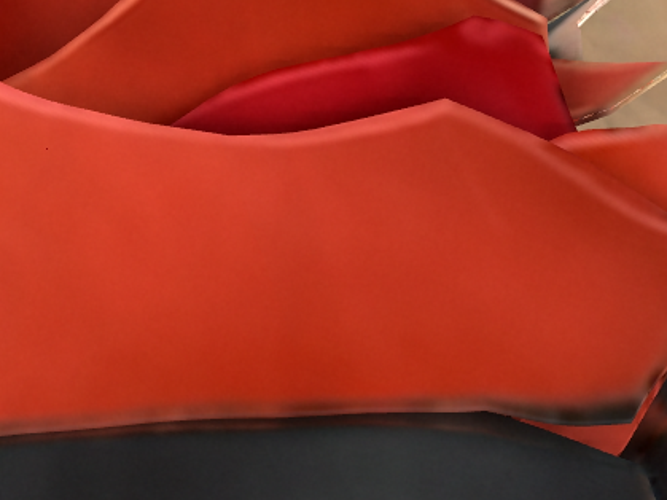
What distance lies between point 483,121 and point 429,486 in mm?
58

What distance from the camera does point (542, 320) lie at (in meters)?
0.46

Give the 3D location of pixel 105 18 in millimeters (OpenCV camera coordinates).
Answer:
(-34, -34, 493)

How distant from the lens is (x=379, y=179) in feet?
1.54

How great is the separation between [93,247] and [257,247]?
23mm

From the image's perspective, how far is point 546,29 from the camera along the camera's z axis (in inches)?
19.56

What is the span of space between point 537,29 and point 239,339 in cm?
7.7

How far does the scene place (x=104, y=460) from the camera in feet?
1.45

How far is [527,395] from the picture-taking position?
45.8 cm

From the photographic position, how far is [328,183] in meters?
0.47

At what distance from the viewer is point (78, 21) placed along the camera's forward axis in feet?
1.70

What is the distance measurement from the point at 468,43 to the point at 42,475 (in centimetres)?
9.7

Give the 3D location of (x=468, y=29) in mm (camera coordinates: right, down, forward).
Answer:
(20, -33, 487)

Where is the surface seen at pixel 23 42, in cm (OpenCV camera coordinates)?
(-4.8, -3.2, 51.1)

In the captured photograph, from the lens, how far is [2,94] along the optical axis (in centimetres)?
45.8

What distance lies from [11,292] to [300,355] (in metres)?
0.04

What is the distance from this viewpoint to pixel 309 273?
0.46 m
